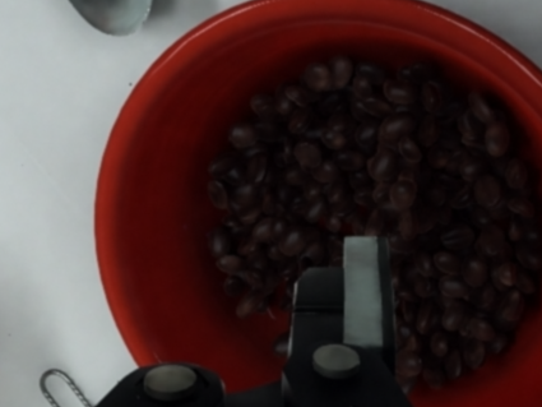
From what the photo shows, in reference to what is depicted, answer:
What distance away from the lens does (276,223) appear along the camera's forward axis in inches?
13.74

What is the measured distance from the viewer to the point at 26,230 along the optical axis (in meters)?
0.41

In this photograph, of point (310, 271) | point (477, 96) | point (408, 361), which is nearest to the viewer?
point (310, 271)

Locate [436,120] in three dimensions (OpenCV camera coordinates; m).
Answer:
(0.052, -0.026, 0.323)

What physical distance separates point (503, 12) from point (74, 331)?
0.688 feet

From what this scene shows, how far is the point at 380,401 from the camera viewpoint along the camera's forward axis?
0.11 m

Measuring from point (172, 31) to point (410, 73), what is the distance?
89mm

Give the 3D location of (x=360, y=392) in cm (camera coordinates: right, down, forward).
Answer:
(1.0, 2.0, 11.4)

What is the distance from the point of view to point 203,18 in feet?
1.16

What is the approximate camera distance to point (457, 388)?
13.71 inches

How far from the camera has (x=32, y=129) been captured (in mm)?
393

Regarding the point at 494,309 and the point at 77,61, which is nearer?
the point at 494,309

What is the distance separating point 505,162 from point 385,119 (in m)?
0.04

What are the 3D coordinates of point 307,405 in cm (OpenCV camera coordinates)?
(0.4, 2.1, 11.2)

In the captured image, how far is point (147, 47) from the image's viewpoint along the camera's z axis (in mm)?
365

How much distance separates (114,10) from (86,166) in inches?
2.73

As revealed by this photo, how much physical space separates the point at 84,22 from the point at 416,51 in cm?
12.3

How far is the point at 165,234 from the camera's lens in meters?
0.35

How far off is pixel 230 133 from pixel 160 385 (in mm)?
227

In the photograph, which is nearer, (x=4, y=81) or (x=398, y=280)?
(x=398, y=280)

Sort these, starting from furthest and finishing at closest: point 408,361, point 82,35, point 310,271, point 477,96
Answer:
point 82,35, point 408,361, point 477,96, point 310,271

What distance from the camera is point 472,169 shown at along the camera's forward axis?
0.32 m
